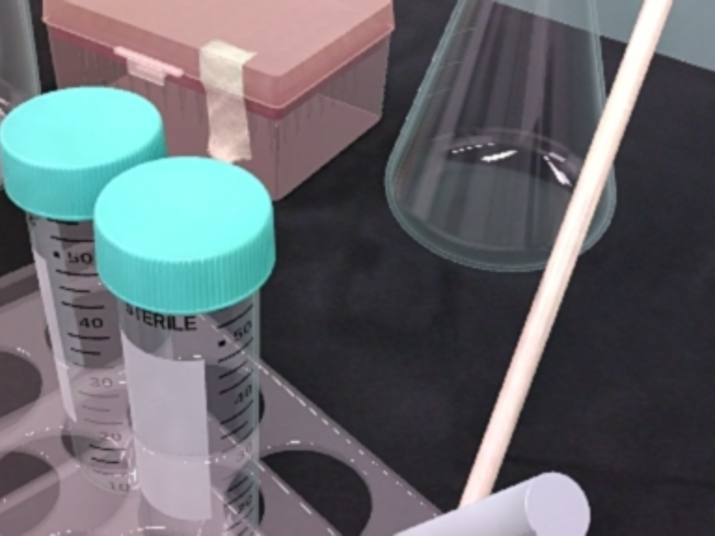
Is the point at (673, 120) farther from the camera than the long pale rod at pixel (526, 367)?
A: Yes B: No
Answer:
A
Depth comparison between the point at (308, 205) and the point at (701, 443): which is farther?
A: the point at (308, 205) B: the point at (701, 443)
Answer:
A
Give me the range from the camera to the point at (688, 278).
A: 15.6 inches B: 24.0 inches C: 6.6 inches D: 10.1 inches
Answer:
A
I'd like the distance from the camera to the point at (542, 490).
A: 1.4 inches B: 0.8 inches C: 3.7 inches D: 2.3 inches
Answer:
C
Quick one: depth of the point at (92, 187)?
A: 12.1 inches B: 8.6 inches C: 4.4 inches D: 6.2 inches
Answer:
B
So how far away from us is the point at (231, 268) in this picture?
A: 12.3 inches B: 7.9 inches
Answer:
B
